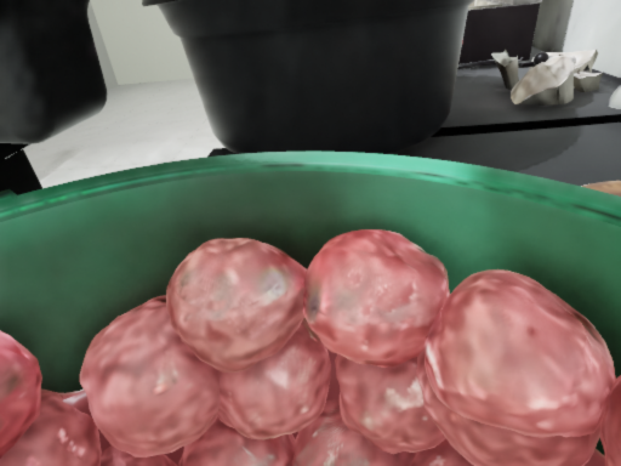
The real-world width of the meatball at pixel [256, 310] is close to 6.0 cm.
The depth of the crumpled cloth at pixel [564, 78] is 69.7 cm.
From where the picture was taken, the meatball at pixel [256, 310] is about 16.8 cm away.
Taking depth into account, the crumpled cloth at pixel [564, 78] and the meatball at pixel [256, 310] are 76.4 cm apart.
